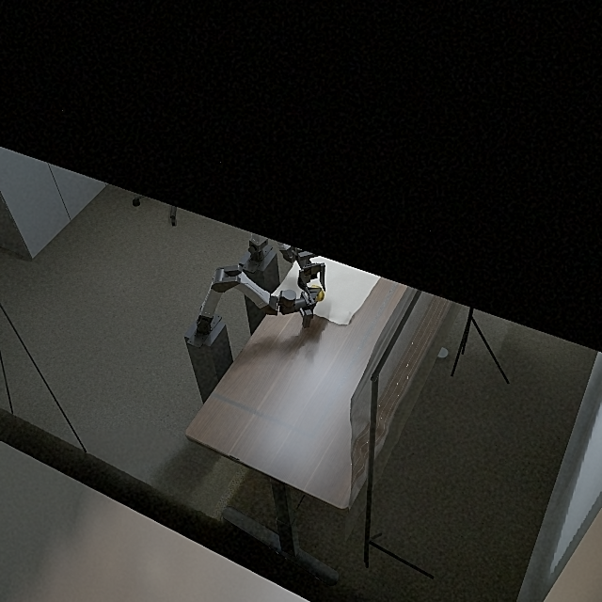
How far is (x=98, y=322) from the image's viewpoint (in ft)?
14.987

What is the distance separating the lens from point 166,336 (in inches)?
176.00

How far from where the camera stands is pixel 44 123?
5.850 feet

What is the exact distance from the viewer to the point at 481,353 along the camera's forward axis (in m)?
4.277

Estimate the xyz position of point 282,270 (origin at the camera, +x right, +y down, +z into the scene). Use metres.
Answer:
(-0.119, -0.198, 4.772)

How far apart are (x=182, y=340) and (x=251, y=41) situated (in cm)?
270.2

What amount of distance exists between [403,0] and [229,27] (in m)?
0.500

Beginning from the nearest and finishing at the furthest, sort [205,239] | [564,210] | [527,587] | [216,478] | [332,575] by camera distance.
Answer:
[564,210] < [527,587] < [332,575] < [216,478] < [205,239]

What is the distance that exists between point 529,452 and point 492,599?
80.7 centimetres

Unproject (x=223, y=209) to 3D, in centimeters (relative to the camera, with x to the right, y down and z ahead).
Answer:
(-16.4, -19.4, 155.7)

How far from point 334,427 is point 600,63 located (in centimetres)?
173.5

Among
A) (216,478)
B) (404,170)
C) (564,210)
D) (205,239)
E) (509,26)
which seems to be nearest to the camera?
(564,210)

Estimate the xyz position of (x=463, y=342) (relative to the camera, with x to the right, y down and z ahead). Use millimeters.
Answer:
(899, 232, 4077)

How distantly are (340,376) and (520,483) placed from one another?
4.135 ft

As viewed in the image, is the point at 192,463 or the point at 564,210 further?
the point at 192,463

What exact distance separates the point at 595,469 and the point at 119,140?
1594 mm

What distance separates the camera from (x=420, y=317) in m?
2.868

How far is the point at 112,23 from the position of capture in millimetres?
2070

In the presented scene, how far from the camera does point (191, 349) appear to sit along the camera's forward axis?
11.236 ft

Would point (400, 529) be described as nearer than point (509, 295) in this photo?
No

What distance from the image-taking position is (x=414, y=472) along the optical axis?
3815 mm

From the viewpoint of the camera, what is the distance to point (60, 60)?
1961mm

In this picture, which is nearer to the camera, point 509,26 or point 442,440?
point 509,26
